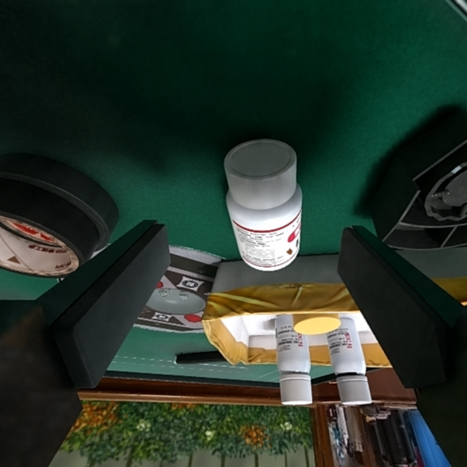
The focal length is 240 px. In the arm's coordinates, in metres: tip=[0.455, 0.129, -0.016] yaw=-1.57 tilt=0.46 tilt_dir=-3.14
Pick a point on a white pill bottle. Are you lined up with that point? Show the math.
White pill bottle: pixel (275, 237)
Spot straight below the gripper: (255, 194)
Error right in the image ~ 0.010 m
Error up in the image ~ -0.024 m
Image right, in the arm's axes = (cos(yaw), sin(yaw)) = (cos(-1.57), sin(-1.57)) = (0.001, -1.000)
Image up, in the arm's axes = (-sin(yaw), cos(yaw)) = (1.000, 0.001)
Move = error right * image right + error up * image up = 0.010 * (0.001, -1.000) + (-0.024) * (1.000, 0.001) = (-0.024, -0.010) m
Goal = tip + move = (0.455, 0.129) + (-0.024, -0.010) = (0.431, 0.119) m
Length of the move = sqrt((-0.024)**2 + (-0.010)**2) = 0.026 m
Lined up (within 0.02 m)? 0.026 >= 0.02, so no
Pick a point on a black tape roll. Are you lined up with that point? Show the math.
Black tape roll: pixel (79, 240)
Spot straight below the gripper: (255, 194)
Error right in the image ~ -0.086 m
Error up in the image ~ -0.037 m
Image right, in the arm's axes = (cos(yaw), sin(yaw)) = (cos(-1.57), sin(-1.57)) = (0.001, -1.000)
Image up, in the arm's axes = (-sin(yaw), cos(yaw)) = (1.000, 0.001)
Move = error right * image right + error up * image up = -0.086 * (0.001, -1.000) + (-0.037) * (1.000, 0.001) = (-0.037, 0.086) m
Goal = tip + move = (0.455, 0.129) + (-0.037, 0.086) = (0.418, 0.215) m
Length of the move = sqrt((-0.037)**2 + 0.086**2) = 0.094 m
Lined up (within 0.02 m)? 0.094 >= 0.02, so no
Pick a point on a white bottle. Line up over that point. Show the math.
White bottle: pixel (291, 358)
Spot straight below the gripper: (255, 194)
Error right in the image ~ 0.043 m
Error up in the image ~ -0.196 m
Image right, in the arm's axes = (cos(yaw), sin(yaw)) = (cos(-1.57), sin(-1.57)) = (0.001, -1.000)
Image up, in the arm's axes = (-sin(yaw), cos(yaw)) = (1.000, 0.001)
Move = error right * image right + error up * image up = 0.043 * (0.001, -1.000) + (-0.196) * (1.000, 0.001) = (-0.196, -0.043) m
Goal = tip + move = (0.455, 0.129) + (-0.196, -0.043) = (0.259, 0.086) m
Length of the move = sqrt((-0.196)**2 + (-0.043)**2) = 0.201 m
Lined up to begin with (within 0.02 m)? 0.201 >= 0.02, so no
